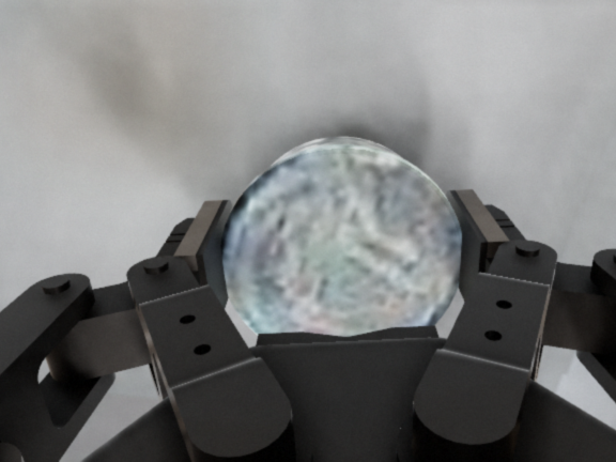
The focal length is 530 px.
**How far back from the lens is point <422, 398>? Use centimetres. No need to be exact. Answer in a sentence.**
That's 6 centimeters.

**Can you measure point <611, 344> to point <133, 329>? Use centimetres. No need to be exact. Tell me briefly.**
10 centimeters or so.

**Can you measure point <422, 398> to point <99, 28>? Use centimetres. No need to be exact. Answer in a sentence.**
I get 14 centimeters.

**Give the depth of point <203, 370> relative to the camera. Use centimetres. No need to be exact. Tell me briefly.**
7 centimeters, roughly.

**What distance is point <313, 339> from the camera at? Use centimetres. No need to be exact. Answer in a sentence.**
It's about 9 centimeters away.

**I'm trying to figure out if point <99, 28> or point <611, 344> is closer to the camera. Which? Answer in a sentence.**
Point <611, 344> is nearer the lens.

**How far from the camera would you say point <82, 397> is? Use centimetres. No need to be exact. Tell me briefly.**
Roughly 11 centimeters.

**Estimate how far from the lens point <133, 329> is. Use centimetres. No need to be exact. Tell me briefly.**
Somewhere near 11 centimeters.

